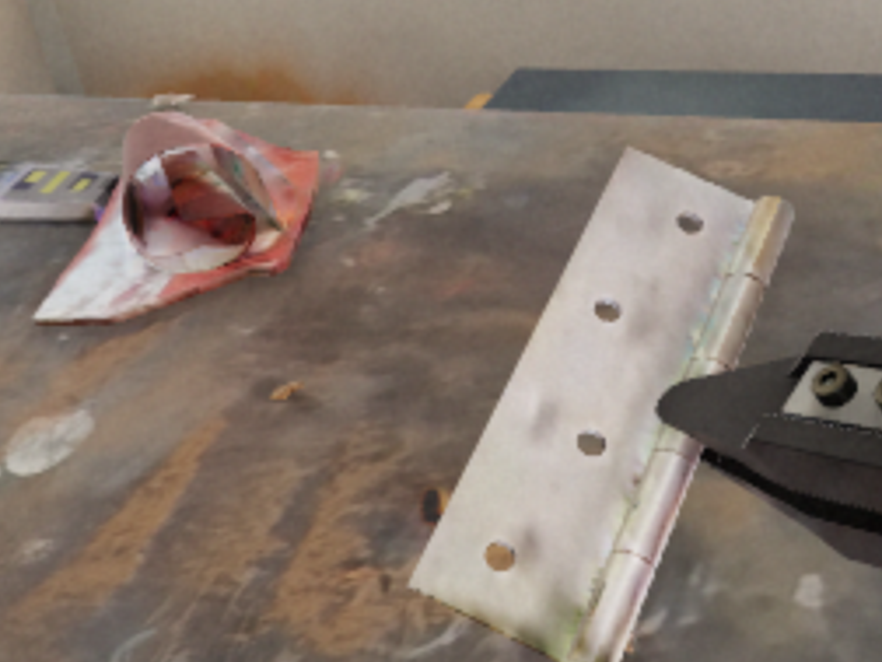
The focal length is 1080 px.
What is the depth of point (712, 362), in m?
0.19
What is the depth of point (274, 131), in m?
0.79
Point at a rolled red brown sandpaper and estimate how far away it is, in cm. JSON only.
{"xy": [197, 243], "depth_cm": 62.6}
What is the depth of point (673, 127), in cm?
71.0
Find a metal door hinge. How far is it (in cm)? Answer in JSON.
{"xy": [677, 288], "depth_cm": 20.0}
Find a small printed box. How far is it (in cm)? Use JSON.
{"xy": [19, 187], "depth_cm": 69.7}
